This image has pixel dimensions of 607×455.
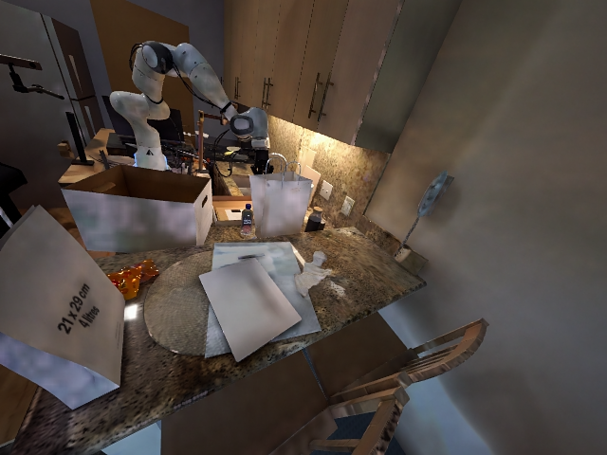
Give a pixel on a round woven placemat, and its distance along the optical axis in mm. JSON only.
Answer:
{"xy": [180, 298], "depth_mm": 537}

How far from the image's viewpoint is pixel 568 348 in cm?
56.5

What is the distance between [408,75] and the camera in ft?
2.455

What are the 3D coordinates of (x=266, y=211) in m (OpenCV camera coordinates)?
(-0.173, -0.072, 0.857)

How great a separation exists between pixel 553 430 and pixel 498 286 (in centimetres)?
46.4

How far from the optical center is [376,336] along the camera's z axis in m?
0.885

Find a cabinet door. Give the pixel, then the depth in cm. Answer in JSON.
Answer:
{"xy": [375, 34], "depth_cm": 65.9}

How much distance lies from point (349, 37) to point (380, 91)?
26.4 centimetres

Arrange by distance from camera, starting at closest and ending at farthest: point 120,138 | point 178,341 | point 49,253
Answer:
1. point 49,253
2. point 178,341
3. point 120,138

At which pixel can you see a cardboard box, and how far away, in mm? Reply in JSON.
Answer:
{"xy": [183, 211], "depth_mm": 723}

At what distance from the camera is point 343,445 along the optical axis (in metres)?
0.386

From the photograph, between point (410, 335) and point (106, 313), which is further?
point (410, 335)

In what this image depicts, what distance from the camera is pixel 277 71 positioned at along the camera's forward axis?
1.259 m

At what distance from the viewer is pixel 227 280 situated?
610 millimetres

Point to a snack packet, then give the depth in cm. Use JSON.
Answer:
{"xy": [130, 283], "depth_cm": 51.7}

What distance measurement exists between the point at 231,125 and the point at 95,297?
78.2 cm

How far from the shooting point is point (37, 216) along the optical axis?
0.300m

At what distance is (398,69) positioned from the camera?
0.712 metres

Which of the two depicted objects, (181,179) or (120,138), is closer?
(181,179)

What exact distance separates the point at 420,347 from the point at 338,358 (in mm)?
363

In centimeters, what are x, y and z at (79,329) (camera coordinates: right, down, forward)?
(-36.8, 16.7, 30.5)

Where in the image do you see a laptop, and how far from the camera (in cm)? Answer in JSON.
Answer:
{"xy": [242, 293], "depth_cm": 58.2}

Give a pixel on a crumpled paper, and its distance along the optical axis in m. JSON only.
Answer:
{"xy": [302, 283], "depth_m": 0.648}
